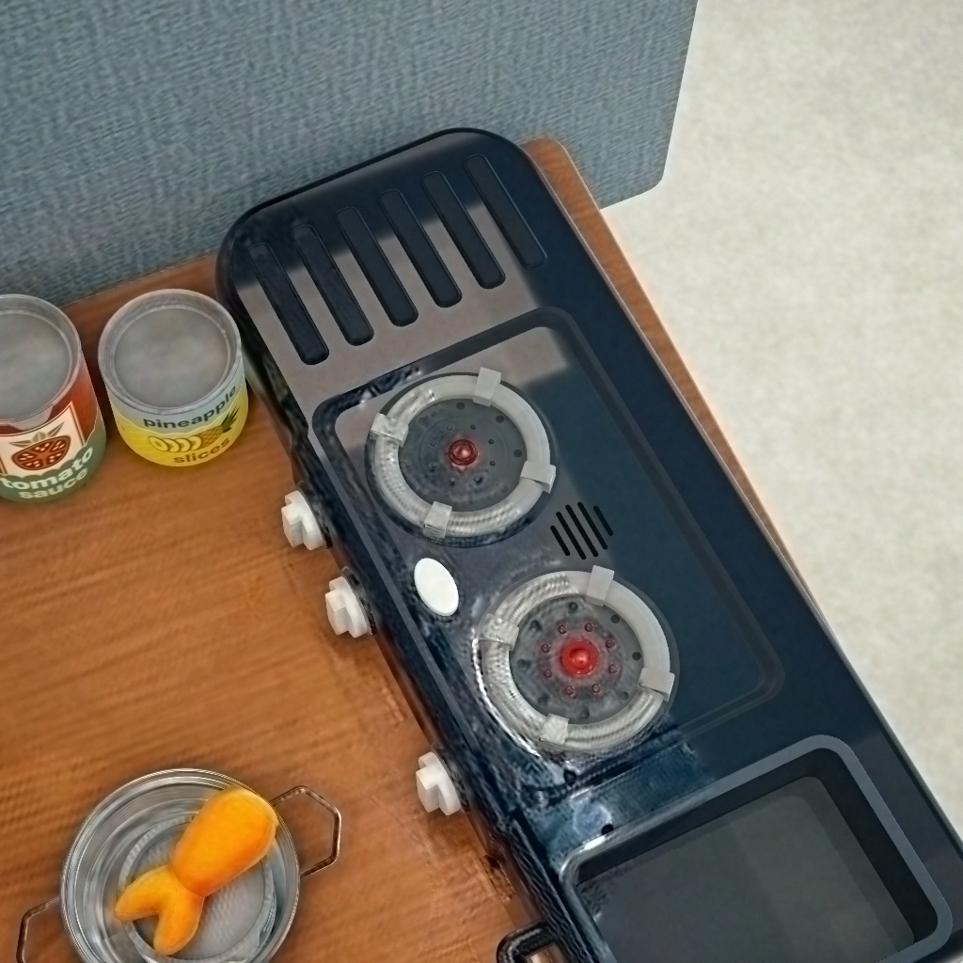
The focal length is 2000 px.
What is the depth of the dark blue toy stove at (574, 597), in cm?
91.5
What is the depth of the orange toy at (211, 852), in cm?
82.6
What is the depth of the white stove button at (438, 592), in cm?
93.5
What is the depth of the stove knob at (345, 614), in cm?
95.1
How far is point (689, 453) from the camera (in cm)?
93.1
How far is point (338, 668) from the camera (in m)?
0.926
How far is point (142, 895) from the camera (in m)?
0.832
